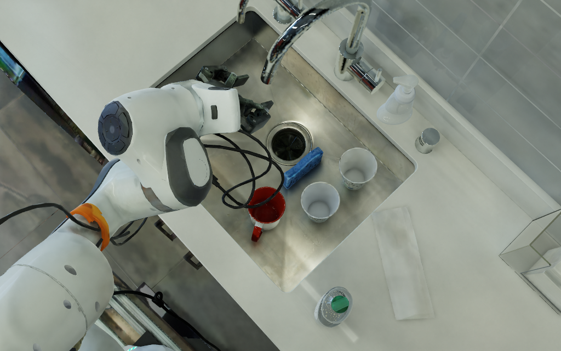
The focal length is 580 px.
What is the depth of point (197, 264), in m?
1.518
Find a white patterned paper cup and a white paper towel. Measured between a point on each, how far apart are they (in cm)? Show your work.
White patterned paper cup: at (321, 199), depth ≈ 142.5 cm
White paper towel: at (398, 249), depth ≈ 124.2 cm
Gap across the image ≈ 18.1 cm
Depth gap = 142.5 − 124.2 = 18.3 cm
Straight-line distance = √(gap across the image² + depth gap²) = √(18.1² + 18.3²) = 25.7 cm
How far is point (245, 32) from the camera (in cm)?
149.2
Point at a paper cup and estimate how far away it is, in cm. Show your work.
Pixel: (351, 168)
Edges: (352, 148), (364, 184)
Apparent size = √((364 − 352)² + (184 − 148)²) = 38 px
Real size ≈ 9.0 cm
Depth = focal length × real size / apparent size = 580 × 9.0 / 38 = 137.4 cm
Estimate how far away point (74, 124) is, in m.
1.757
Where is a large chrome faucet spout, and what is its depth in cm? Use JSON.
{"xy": [284, 45], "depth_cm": 99.2}
